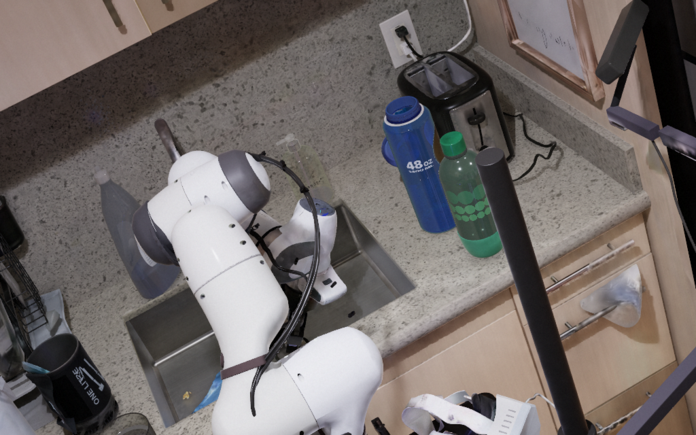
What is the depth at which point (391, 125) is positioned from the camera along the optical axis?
1986 millimetres

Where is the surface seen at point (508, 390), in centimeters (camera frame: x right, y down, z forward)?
(31.5, 34.1, 213.5)

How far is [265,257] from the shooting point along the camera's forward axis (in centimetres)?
195.7

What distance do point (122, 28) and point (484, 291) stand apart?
783 mm

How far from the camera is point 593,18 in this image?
1850mm

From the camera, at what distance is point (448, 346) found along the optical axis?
2028 mm

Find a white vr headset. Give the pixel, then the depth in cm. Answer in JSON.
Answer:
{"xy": [414, 413], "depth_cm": 182.9}

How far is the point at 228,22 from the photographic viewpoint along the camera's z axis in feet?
7.20

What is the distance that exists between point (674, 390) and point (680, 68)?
74.7cm

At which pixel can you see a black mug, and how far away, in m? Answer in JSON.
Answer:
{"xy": [88, 403], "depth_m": 1.942}

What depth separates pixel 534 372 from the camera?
7.020 feet

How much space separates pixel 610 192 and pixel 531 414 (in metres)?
0.51

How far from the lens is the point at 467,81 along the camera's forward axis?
2.15 metres

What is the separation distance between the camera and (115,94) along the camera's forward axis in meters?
2.17

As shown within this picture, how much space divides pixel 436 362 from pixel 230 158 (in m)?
0.66

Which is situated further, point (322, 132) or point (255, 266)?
point (322, 132)

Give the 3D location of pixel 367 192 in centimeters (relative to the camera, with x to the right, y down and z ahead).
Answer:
(4.1, -5.5, 231.7)

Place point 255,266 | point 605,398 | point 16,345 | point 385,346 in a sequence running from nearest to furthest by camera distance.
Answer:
point 255,266 → point 385,346 → point 16,345 → point 605,398

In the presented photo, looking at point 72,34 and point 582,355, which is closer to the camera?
point 72,34
